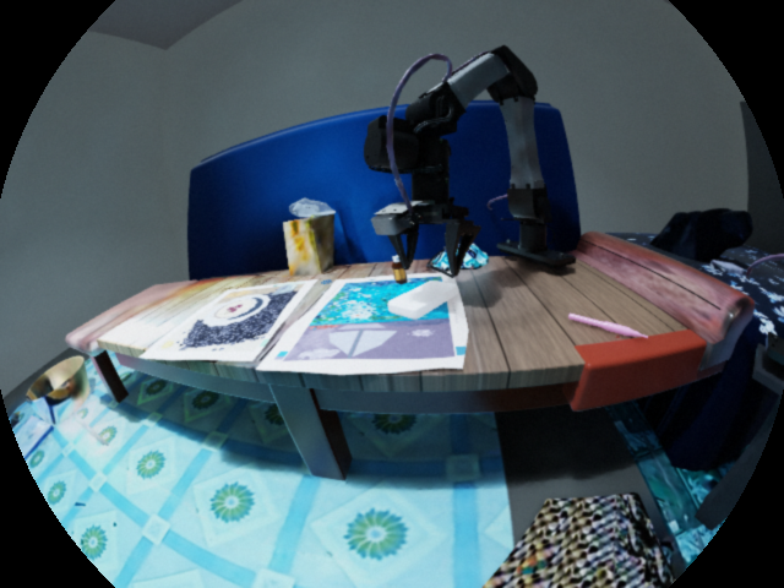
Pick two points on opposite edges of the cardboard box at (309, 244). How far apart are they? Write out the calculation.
Actual size ≈ 12.3 cm
Edge pixels: (285, 246), (333, 243)
Size in the image = sqrt((333 - 285)^2 + (246 - 243)^2) = 48 px
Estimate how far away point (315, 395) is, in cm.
35.5
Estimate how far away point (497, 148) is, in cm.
66.0
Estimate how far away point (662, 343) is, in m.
0.226
